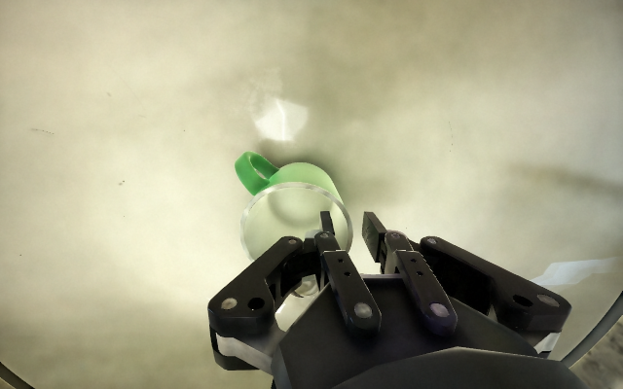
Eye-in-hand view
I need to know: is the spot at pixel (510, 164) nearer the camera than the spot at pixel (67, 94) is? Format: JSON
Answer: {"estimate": false}
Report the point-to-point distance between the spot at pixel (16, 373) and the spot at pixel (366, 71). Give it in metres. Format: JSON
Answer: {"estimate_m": 0.336}
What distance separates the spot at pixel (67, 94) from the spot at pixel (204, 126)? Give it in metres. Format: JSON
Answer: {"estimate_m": 0.089}
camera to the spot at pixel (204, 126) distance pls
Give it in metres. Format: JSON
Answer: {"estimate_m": 0.204}
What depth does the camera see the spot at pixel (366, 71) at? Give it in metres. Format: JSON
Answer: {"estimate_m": 0.187}
